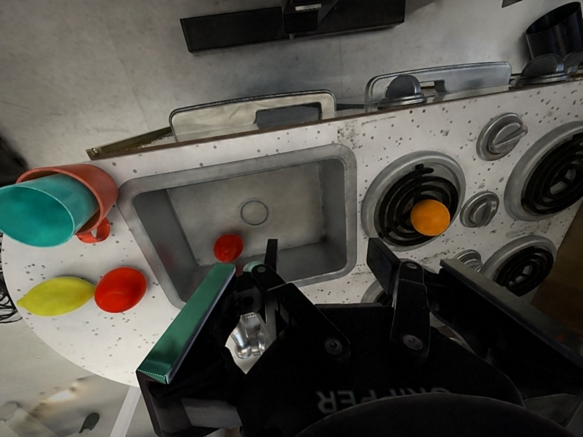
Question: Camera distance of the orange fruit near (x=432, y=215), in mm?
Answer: About 247 millimeters.

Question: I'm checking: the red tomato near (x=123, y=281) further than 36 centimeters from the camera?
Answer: No.

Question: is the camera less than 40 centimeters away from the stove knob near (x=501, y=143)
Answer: Yes.

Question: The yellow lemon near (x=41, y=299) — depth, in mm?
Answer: About 227 millimeters.

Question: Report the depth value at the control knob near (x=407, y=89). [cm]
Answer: About 27 centimeters.

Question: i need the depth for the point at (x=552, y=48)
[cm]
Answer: About 70 centimeters.

